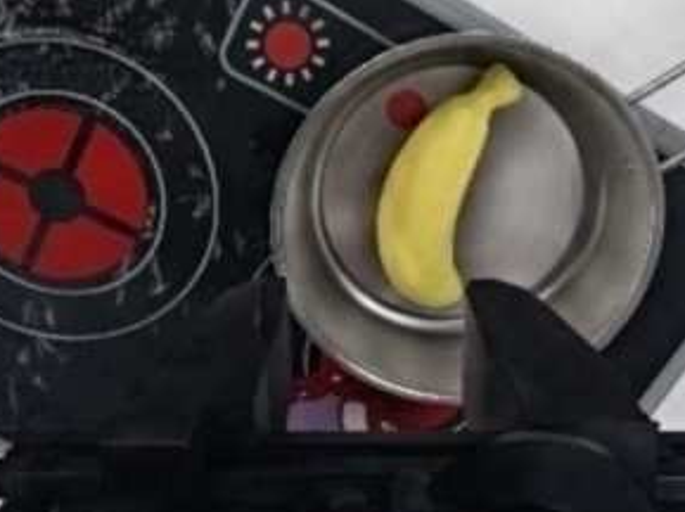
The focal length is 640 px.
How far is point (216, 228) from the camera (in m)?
0.188
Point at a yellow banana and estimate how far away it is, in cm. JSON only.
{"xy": [442, 171], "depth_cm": 16.4}
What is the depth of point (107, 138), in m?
0.179
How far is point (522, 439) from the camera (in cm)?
7.0
